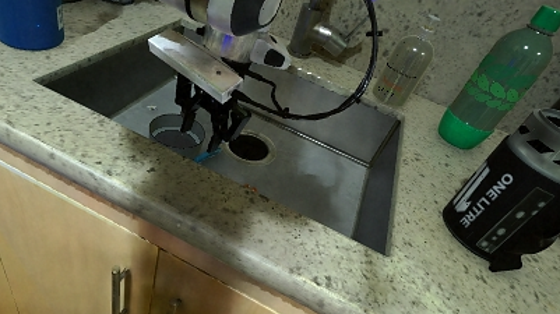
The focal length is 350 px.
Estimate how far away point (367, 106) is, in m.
0.739
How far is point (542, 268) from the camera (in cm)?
46.9
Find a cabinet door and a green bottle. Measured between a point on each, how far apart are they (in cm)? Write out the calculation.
Cabinet door: pixel (66, 299), depth ≈ 69.5 cm
Green bottle: pixel (455, 124), depth ≈ 64.3 cm
Difference across the image ≈ 81.3 cm
Depth difference = 69.5 - 64.3 = 5.2 cm
Distance = sqrt(difference across the image^2 + depth difference^2) = sqrt(81.3^2 + 5.2^2) = 81.5 cm
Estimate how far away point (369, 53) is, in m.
0.801
